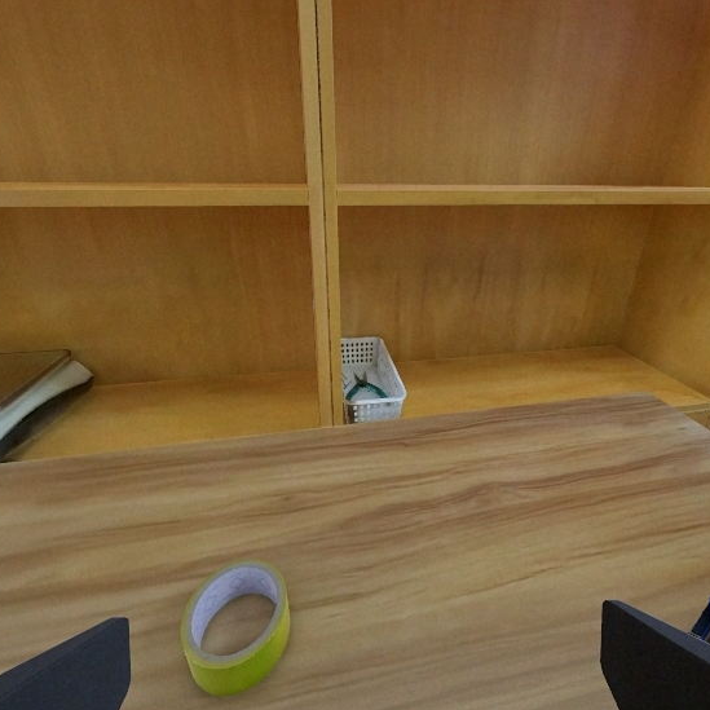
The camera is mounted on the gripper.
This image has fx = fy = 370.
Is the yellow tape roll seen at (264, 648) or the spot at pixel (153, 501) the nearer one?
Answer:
yellow tape roll seen at (264, 648)
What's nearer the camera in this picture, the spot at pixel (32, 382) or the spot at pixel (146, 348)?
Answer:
spot at pixel (32, 382)
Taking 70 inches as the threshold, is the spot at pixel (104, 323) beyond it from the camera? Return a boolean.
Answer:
false
